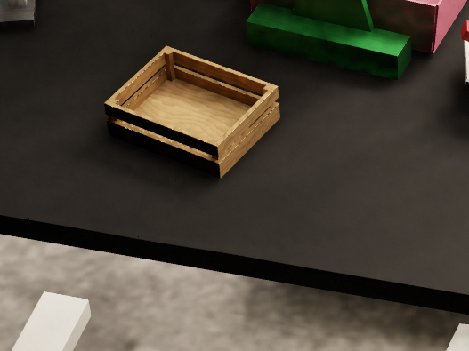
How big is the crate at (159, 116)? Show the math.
Actual size: about 12.1 cm
Edges: (124, 84), (260, 136)
Apparent size = sqrt((260 - 124)^2 + (136 - 84)^2) = 146 px
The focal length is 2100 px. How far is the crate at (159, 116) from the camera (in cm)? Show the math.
Depth = focal length * actual size / apparent size = 2100 * 12.1 / 146 = 174.0 cm
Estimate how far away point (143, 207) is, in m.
1.658
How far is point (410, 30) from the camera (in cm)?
177.6
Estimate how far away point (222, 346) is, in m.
2.616
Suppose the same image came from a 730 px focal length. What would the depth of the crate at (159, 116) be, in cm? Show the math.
Depth = focal length * actual size / apparent size = 730 * 12.1 / 146 = 60.5 cm
